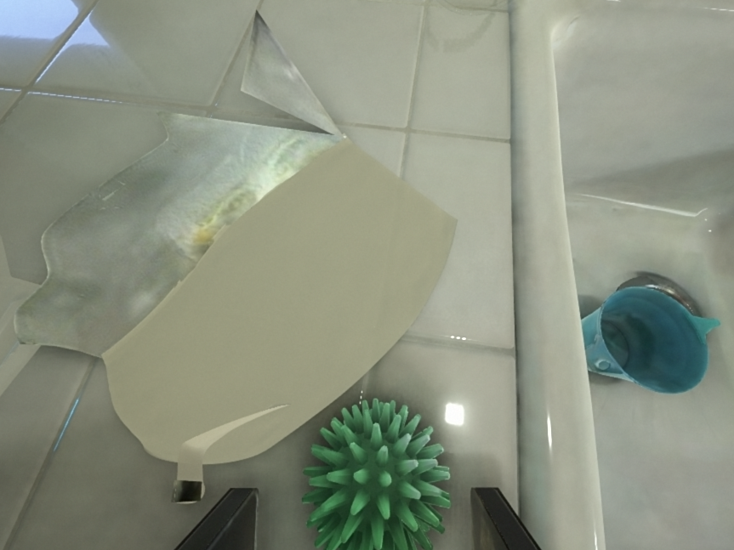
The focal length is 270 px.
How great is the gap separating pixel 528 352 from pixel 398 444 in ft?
0.218

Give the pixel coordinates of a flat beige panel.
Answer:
(233, 320)

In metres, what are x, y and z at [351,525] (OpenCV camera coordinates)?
(-0.003, 0.058, 0.060)

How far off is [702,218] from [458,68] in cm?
41.1

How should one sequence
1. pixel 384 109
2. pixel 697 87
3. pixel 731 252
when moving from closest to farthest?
pixel 384 109
pixel 697 87
pixel 731 252

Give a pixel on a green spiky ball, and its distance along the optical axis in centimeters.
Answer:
(379, 464), 6.6 centimeters

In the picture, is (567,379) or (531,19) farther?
(531,19)

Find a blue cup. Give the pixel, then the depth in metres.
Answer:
[668,343], 0.245 metres

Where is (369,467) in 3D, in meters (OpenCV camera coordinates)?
(0.002, 0.050, 0.067)

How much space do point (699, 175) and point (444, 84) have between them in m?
0.359

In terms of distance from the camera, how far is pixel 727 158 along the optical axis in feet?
0.871

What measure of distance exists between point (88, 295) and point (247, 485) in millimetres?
96

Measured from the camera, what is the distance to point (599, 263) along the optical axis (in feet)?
1.054

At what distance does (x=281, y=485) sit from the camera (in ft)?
0.308

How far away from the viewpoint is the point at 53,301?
111mm

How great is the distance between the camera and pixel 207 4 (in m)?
0.199

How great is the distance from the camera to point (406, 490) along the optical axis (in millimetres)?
62

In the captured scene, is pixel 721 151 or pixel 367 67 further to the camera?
pixel 721 151

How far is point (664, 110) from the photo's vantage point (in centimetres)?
24.1

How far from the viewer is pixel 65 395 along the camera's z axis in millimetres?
111
